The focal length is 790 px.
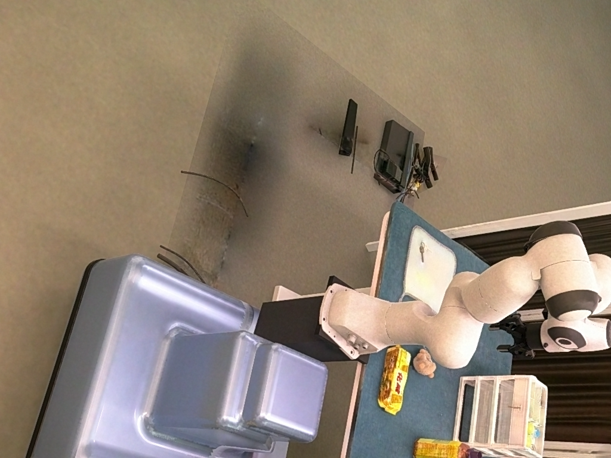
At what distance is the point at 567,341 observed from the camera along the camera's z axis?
1998mm

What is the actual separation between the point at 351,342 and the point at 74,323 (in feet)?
2.510

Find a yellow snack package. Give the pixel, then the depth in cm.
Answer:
(396, 371), 219.8 cm

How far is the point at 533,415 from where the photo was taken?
7.728ft

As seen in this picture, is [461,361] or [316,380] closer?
[461,361]

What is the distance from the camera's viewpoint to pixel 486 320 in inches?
70.28

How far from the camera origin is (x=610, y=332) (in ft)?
6.647

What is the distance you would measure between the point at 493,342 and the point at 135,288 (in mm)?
1221

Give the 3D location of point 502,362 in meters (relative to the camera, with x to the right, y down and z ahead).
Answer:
(0.660, 0.450, 2.656)

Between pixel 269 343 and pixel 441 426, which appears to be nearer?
pixel 269 343

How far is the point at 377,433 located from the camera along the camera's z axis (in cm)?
216.7

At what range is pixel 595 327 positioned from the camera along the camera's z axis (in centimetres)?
200.1

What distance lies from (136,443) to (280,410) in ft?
1.384

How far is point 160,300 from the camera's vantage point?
215.6 cm

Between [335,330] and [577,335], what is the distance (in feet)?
2.009

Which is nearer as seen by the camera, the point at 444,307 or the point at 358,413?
the point at 444,307

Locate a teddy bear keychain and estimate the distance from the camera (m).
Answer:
(420,360), 2.291 m

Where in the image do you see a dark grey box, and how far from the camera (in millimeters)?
[400,144], 3561 millimeters

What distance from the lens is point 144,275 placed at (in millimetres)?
2122

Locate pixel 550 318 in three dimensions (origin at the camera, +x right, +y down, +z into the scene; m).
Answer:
(0.624, 0.229, 2.017)
